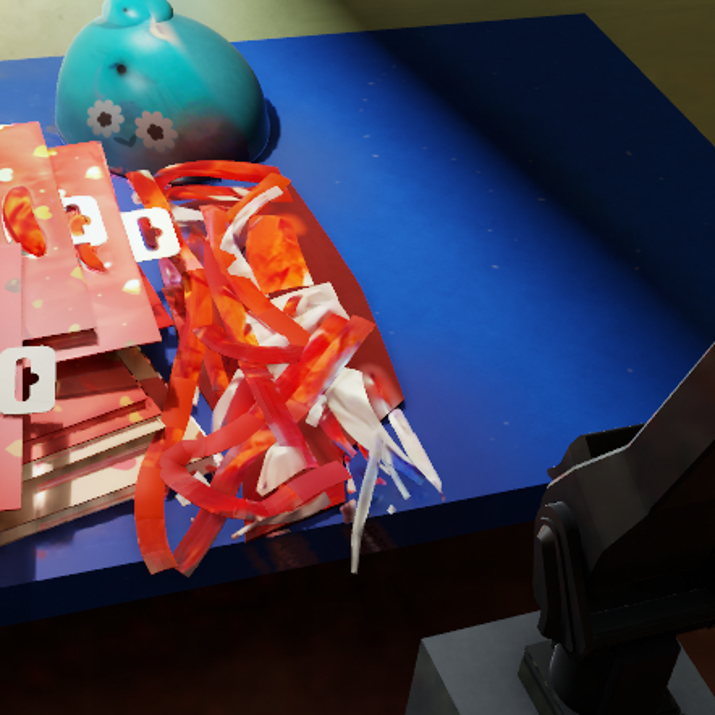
Depth to the red ribbon located at (301, 489), please. Reply in plain English.
I'd say 3.2 feet.
Of the spot at (334, 594) and the teal desk lamp located at (164, 94), is the latter farther from the camera?
no
Say the depth of the spot at (503, 489). Reply in plain English.
It's 3.4 feet away.
